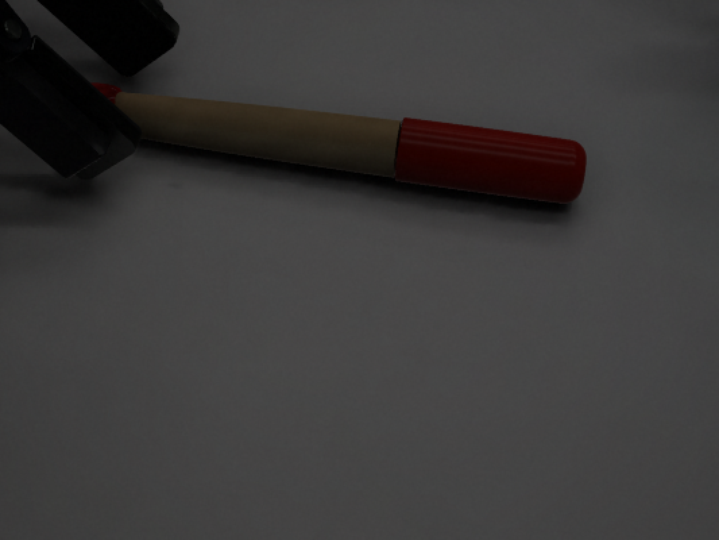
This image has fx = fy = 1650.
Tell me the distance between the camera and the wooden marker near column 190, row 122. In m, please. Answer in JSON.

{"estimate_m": 0.421}

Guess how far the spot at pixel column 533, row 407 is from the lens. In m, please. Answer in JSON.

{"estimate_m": 0.376}

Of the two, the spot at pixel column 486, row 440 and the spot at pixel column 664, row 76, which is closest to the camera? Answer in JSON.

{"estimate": "spot at pixel column 486, row 440"}

